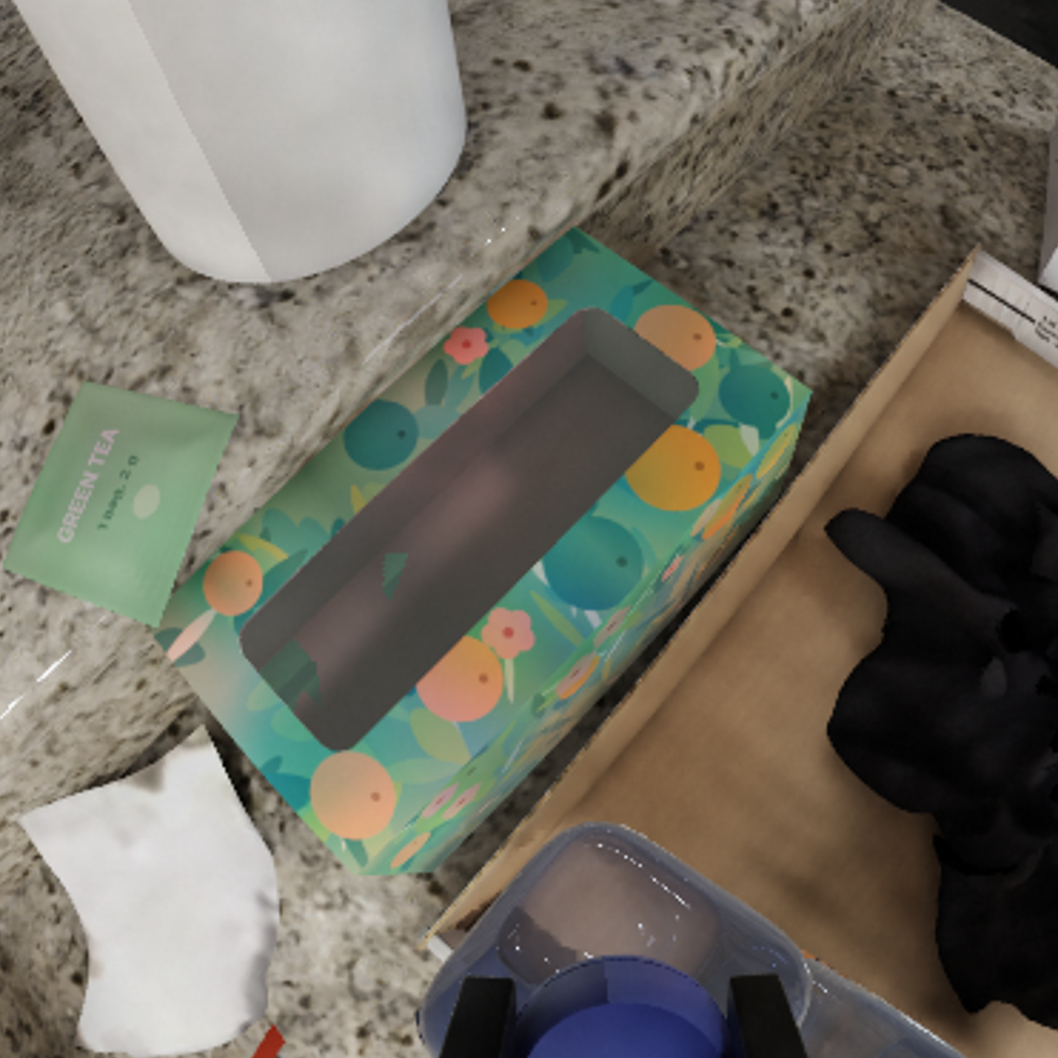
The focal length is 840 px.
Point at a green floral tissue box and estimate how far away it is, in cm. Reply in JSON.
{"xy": [577, 460], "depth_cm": 28.3}
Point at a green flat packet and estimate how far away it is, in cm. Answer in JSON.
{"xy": [124, 443], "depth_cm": 25.5}
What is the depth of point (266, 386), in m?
0.27
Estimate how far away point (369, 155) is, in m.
0.26
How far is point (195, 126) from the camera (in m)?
0.21
